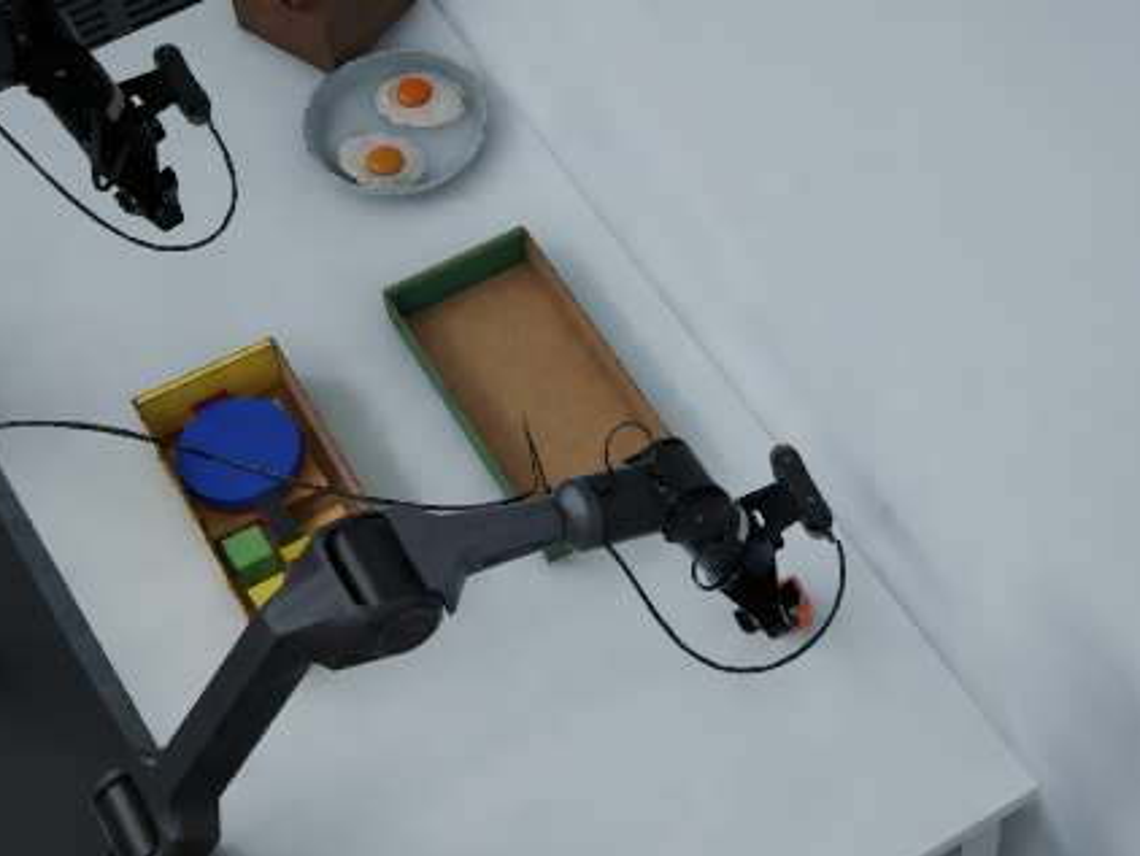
Planning a pinch grasp on the grey plate: how wide is it? Tell me briefly. Looks like 0.18 metres.
Quick check: how far is the green block seen at 244,563 from the grey plate seen at 330,109? Tell me briefly. approx 0.56 metres
which one closer to camera, the green block seen at 244,563 or the grey plate? Answer in a sentence. The green block is in front.
